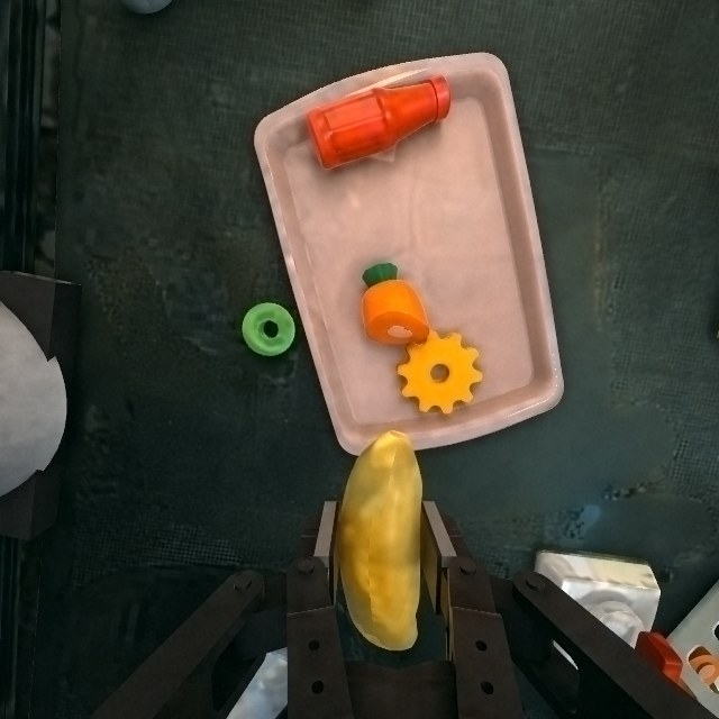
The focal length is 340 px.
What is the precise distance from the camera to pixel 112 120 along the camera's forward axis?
8.31 inches

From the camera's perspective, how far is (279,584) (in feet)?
0.355

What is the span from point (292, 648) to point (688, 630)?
0.320 meters

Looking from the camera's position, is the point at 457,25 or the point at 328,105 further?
the point at 457,25

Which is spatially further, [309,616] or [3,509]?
[3,509]

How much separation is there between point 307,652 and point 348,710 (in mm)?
15

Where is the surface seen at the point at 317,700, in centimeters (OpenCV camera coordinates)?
(-0.8, 6.6, 6.7)

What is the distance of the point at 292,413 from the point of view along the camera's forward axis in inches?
9.24

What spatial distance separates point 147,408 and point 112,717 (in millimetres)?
196

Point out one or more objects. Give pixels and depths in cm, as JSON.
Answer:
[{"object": "green toy ring", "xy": [257, 318], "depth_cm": 21.3}, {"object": "orange toy", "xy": [394, 301], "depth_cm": 18.4}, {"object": "red toy", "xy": [336, 125], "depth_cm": 18.0}, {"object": "yellow toy", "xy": [391, 543], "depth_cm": 13.1}, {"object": "yellow gear", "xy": [453, 382], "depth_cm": 21.8}]

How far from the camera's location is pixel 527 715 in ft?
0.868

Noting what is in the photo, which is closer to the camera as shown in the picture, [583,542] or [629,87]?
[629,87]

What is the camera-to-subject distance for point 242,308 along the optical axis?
22.6cm

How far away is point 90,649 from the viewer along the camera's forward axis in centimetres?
25.9

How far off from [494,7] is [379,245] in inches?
5.99

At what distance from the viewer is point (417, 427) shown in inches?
8.84

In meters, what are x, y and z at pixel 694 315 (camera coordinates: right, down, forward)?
(0.219, -0.029, 0.225)

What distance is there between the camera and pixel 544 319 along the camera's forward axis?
21.2 centimetres
